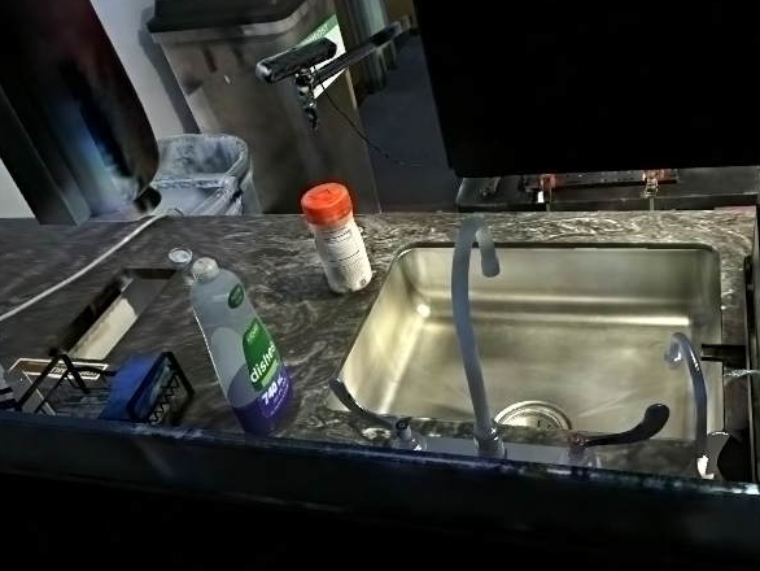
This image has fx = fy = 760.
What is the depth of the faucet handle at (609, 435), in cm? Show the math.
Real span ≈ 11.2 cm
Edge pixels: (570, 450), (669, 414)
Apparent span = √((669 - 570)² + (450 - 414)²) = 105 px
Distance from the camera = focal length · real span / apparent span = 760 · 11.2 / 105 = 81.1 cm
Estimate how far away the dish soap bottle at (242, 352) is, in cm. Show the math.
Real span ≈ 8.6 cm
Edge pixels: (212, 365), (272, 340)
Apparent span = √((272 - 212)² + (365 - 340)²) = 65 px
Distance from the camera = focal length · real span / apparent span = 760 · 8.6 / 65 = 100.6 cm
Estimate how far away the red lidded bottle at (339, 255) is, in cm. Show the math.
Real span ≈ 7.2 cm
Edge pixels: (320, 261), (364, 248)
Apparent span = √((364 - 320)² + (261 - 248)²) = 46 px
Distance from the camera = focal length · real span / apparent span = 760 · 7.2 / 46 = 119.0 cm
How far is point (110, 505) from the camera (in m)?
1.046
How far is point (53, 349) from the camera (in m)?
1.285
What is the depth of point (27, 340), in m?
1.304
